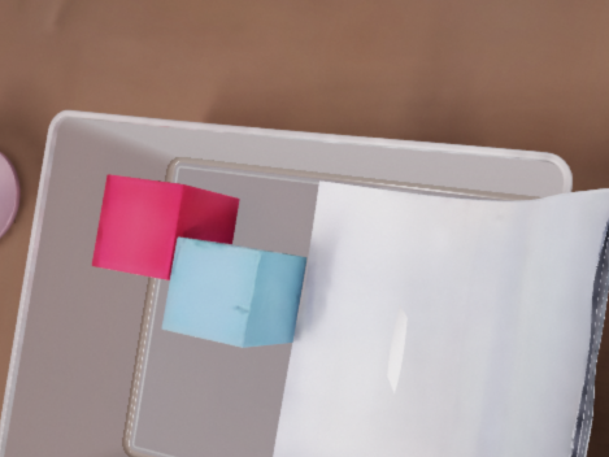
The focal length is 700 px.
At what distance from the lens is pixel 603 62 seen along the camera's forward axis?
16.06 inches

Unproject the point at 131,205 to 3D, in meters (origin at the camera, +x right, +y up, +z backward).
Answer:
(-0.108, 0.014, -0.484)

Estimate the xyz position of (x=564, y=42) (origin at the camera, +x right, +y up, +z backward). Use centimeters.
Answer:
(16.2, 11.7, -42.1)

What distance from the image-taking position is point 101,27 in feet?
1.978

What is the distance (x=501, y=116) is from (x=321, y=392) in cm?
21.8

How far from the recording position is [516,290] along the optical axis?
1.203 feet

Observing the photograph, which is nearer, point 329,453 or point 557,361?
point 557,361

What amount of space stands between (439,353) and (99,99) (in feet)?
1.128

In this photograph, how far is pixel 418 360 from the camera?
441mm

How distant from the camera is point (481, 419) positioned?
1.269 ft

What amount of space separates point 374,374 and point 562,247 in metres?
0.201

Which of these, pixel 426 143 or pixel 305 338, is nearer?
pixel 426 143

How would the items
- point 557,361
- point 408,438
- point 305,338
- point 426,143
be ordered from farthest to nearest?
point 305,338
point 408,438
point 426,143
point 557,361

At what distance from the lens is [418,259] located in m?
0.449

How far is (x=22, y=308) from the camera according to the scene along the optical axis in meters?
0.464

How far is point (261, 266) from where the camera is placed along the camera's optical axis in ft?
1.446

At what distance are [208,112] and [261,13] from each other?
8.2cm
